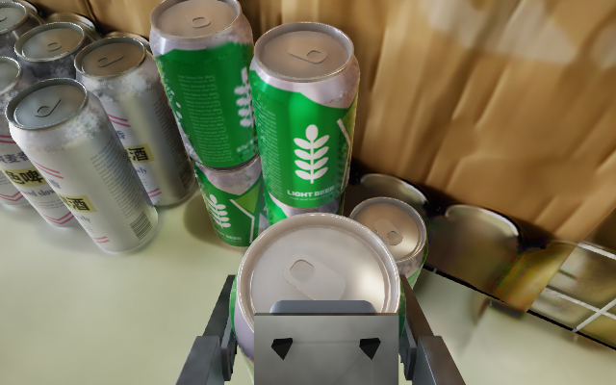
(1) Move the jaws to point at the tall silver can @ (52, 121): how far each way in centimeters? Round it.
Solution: left 18 centimeters and up 4 centimeters
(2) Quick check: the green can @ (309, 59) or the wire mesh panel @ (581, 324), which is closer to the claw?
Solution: the green can
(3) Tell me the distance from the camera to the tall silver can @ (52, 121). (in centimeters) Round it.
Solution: 28 centimeters
